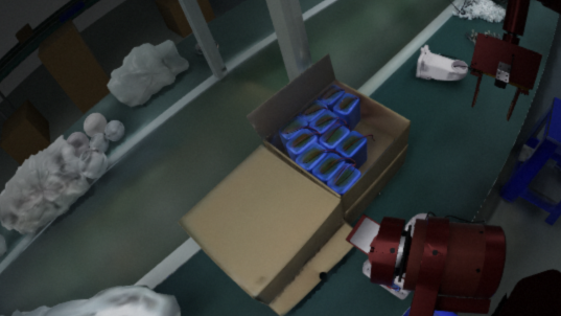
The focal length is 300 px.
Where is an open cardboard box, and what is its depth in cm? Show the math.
Pixel: (319, 74)
Opposite edges: (283, 87), (383, 172)
Size in pixels = √((383 - 283)² + (172 - 87)²) = 131 px
Physical size ≈ 24.8 cm
Distance = focal length · physical size / size in pixels = 300 · 24.8 / 131 = 56.8 cm
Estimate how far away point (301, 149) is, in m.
0.565
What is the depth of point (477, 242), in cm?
17.6
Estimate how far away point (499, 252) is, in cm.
16.4
